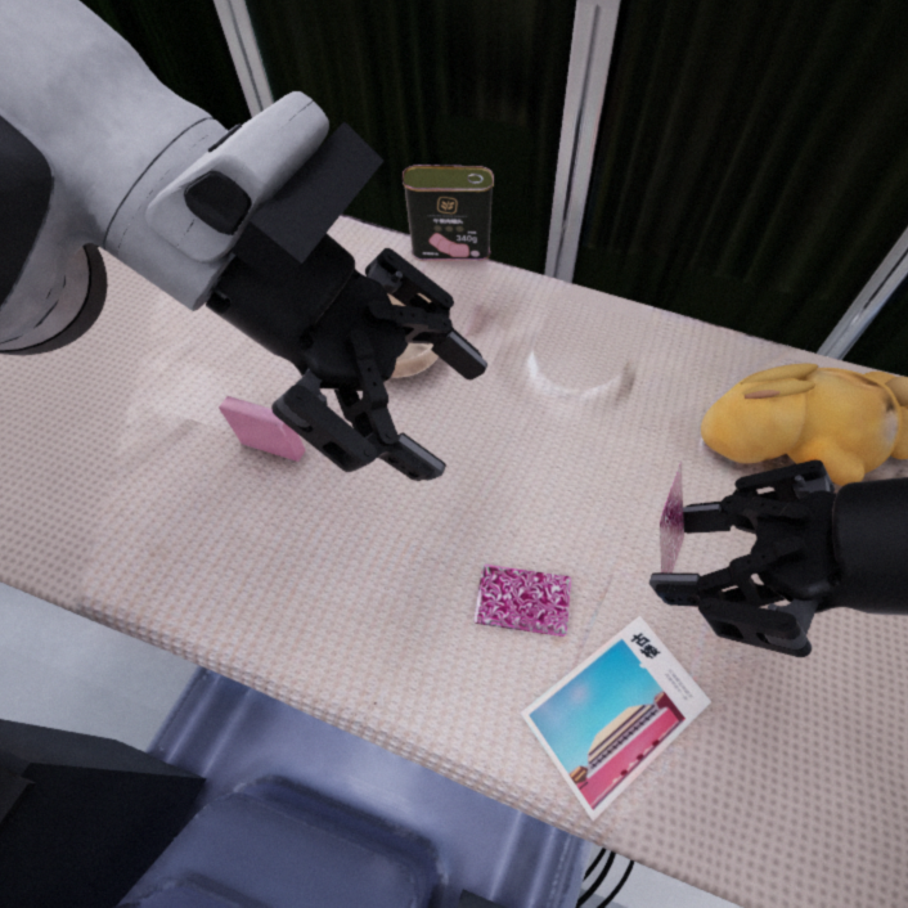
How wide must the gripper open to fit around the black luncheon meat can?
110mm.

